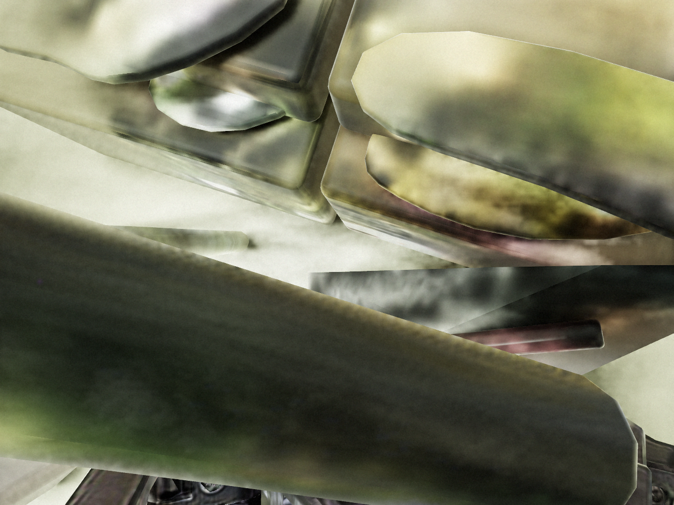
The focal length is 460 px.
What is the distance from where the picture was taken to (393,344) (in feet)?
0.127

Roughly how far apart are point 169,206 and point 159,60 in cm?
13.6

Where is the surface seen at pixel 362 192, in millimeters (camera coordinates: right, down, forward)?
(7, -18, 137)

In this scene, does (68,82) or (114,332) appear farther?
(68,82)

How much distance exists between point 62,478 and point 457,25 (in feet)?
0.833

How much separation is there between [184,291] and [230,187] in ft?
0.536

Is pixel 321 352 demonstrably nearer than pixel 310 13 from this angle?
Yes

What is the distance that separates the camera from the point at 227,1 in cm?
10.6

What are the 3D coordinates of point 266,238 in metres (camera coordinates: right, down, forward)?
(-0.034, -0.007, 0.227)

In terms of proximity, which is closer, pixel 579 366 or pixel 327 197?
pixel 579 366

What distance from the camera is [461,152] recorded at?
9.9cm

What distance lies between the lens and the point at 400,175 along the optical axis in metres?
0.129

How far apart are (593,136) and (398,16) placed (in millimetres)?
52

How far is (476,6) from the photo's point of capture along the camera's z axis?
0.355 feet

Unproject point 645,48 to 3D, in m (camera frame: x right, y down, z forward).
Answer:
(0.069, -0.046, 0.103)

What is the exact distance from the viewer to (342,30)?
130 millimetres

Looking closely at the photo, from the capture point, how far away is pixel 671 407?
0.657 feet

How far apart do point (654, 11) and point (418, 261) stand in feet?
0.433

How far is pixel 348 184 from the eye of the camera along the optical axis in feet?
0.452

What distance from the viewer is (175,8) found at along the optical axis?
0.350 ft

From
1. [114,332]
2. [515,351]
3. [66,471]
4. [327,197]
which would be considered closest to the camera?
[114,332]

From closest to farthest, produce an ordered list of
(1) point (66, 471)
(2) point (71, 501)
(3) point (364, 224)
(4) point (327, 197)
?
(2) point (71, 501) < (4) point (327, 197) < (3) point (364, 224) < (1) point (66, 471)

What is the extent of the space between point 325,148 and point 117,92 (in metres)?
0.069
